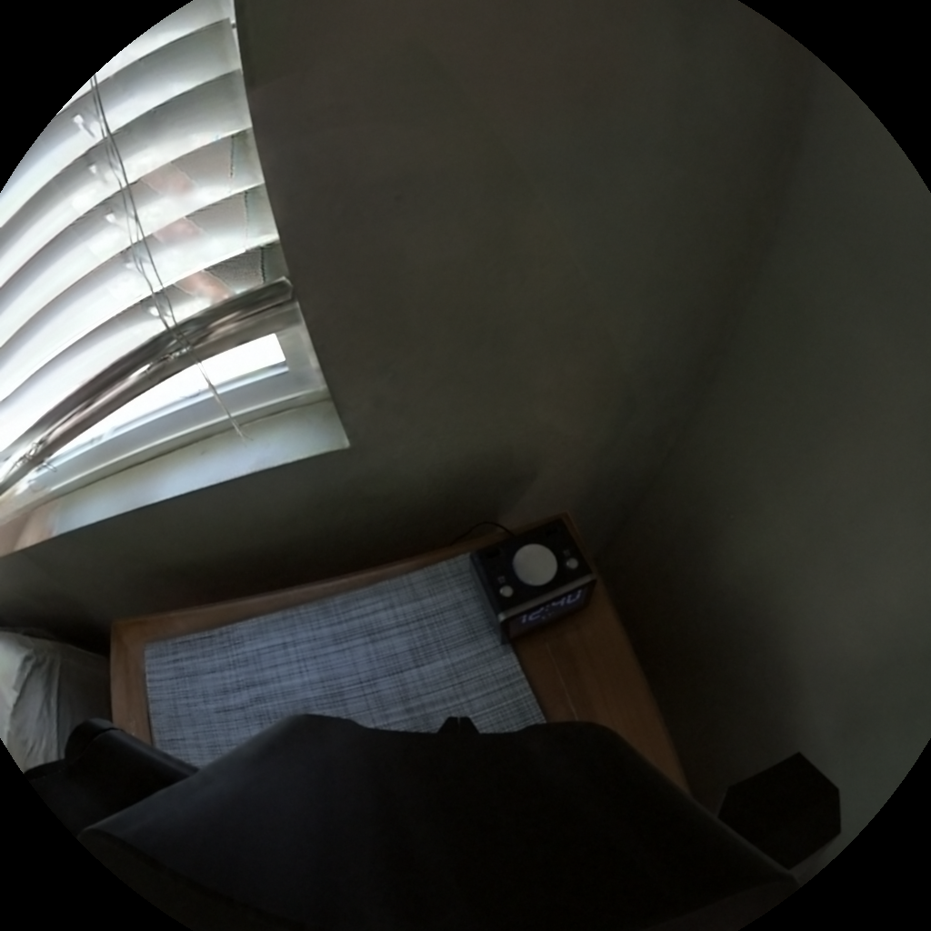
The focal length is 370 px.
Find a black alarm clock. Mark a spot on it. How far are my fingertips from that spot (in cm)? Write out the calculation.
Where the fingertips would meet: at (458, 725), depth: about 12.1 cm
Black alarm clock: at (529, 573), depth: about 31.0 cm
Ahead = object depth - fingertip depth = 31.0 - 12.1 = 18.9 cm
Right of the fingertips: about 5.8 cm
Down from the fingertips: about -0.8 cm
Distance = sqrt(ahead^2 + right^2 + down^2) = sqrt(18.9^2 + 5.8^2 + (-0.8)^2) = 19.8 cm
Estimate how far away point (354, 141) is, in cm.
14.6
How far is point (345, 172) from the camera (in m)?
0.160
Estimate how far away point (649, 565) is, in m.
0.687
